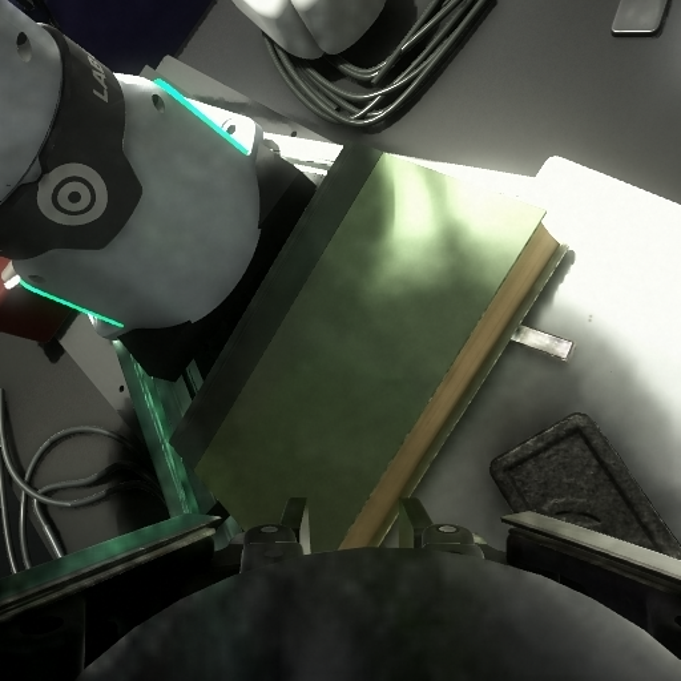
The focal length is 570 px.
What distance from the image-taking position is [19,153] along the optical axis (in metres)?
0.251

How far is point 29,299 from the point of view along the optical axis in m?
0.489

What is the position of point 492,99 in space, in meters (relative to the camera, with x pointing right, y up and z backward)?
(0.106, 0.169, -0.396)

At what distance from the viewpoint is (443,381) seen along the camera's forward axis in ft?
0.905

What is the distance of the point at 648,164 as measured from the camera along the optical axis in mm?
339

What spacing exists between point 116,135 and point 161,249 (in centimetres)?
6.8

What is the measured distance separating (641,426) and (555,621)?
9.96 inches

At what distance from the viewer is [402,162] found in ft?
1.029

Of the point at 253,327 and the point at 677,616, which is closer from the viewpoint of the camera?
the point at 677,616

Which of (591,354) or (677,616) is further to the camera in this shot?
(591,354)

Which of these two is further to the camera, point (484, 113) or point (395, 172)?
point (484, 113)

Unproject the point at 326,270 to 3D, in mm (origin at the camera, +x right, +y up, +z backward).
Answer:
(-8, 40, -322)

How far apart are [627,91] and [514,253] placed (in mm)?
179

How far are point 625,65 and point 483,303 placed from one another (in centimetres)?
21.7

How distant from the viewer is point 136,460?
0.464 m

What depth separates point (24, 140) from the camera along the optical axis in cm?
25.0

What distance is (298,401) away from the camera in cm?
30.7

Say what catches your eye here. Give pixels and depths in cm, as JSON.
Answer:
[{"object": "cable coil", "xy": [418, 69], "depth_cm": 41.6}, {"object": "green book", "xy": [317, 335], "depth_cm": 31.3}]
